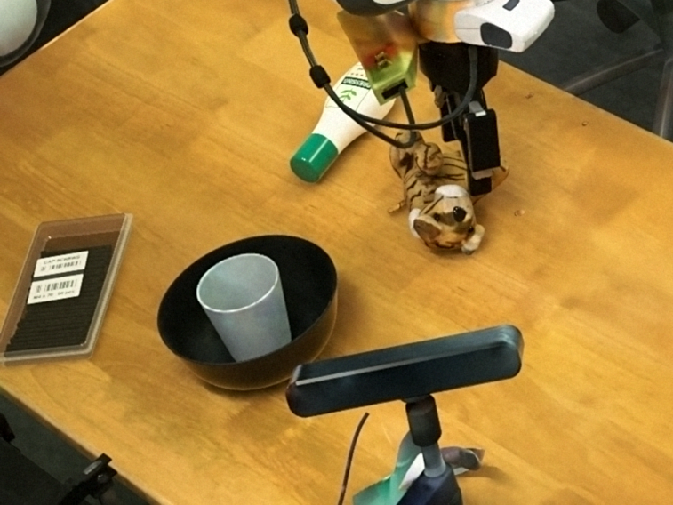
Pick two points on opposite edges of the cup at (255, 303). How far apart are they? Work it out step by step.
Real size: about 7.0 cm
Endpoints: (209, 318), (283, 294)
Apparent size = sqrt((283 - 209)^2 + (318 - 294)^2) = 78 px
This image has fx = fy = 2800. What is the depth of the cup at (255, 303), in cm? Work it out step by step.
Depth = focal length * real size / apparent size = 2800 * 7.0 / 78 = 251.3 cm
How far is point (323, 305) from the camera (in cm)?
259.4
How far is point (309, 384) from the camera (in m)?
2.011
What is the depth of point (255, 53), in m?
2.970
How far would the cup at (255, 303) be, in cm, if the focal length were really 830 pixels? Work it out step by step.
Depth = focal length * real size / apparent size = 830 * 7.0 / 78 = 74.5 cm
